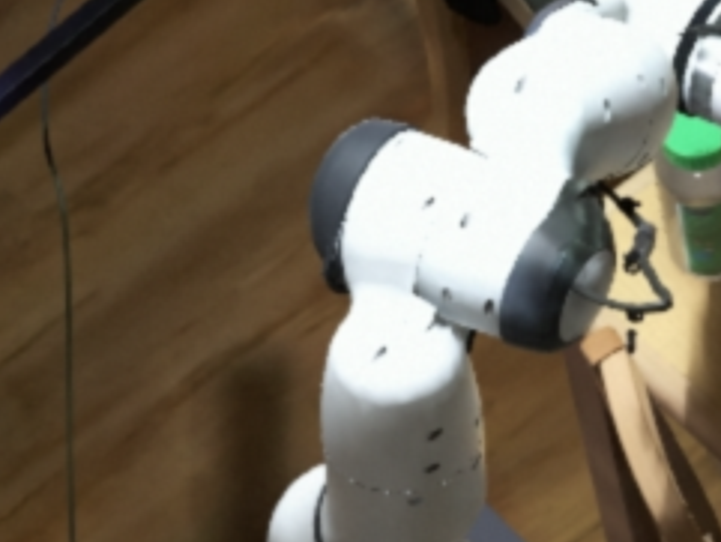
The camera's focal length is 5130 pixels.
> what is distance of point <46, 429> to the camera
Answer in m.
5.15
> What's the as-the-crow-flies distance from point <689, 91> to point <537, 435>, in m?
1.35
> For this image, determine the depth of point <563, 414>. Answer in m.
5.07
> How far back from the lens is point <537, 510>, in m?
5.01
> What's the range from the camera to point <76, 268>, in m?
5.26
> Which one is less deep in the scene, point <599, 172> or point <537, 435>?
point <599, 172>
> How far away from the viewer does point <689, 91> sit, in m?
3.74
